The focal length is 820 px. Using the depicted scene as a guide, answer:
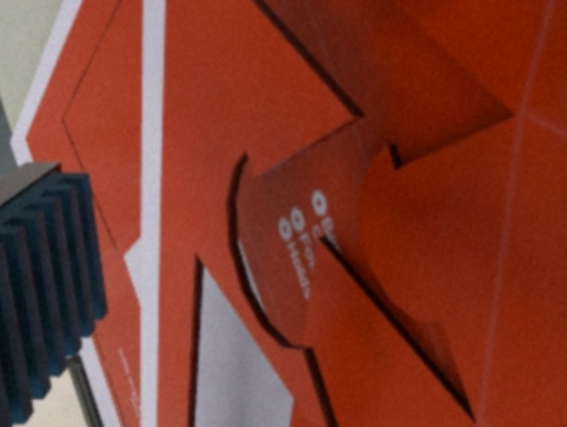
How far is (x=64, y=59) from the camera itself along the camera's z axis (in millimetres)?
359

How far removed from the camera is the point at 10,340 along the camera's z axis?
0.071m

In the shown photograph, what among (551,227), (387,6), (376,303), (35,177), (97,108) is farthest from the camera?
(97,108)

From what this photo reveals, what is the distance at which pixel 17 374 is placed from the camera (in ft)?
0.235

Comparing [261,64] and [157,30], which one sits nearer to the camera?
[261,64]

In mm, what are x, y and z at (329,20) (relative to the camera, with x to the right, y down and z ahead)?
(11, -46, 198)

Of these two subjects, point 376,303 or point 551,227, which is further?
point 376,303

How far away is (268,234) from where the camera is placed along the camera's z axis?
0.244 meters

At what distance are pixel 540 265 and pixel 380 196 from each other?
0.049 metres

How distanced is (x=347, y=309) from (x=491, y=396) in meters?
0.052

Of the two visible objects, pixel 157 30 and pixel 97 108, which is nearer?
pixel 157 30

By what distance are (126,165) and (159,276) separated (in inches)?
4.49

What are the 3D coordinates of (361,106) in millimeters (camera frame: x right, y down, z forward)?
(19, -25, 194)

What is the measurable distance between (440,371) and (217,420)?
138 millimetres

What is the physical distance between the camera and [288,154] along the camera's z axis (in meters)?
0.153

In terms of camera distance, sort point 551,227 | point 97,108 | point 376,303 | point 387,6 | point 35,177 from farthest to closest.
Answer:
point 97,108, point 376,303, point 387,6, point 551,227, point 35,177

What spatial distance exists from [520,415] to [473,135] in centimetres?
5.8

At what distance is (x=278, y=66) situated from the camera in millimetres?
151

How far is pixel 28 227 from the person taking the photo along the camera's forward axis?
0.076 m

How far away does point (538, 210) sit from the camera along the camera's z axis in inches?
5.86

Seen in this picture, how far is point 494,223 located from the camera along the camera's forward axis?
15.9 centimetres

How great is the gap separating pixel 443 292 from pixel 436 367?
21 mm

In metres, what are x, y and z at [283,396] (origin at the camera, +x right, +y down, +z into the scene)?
(0.000, 0.057, 0.256)
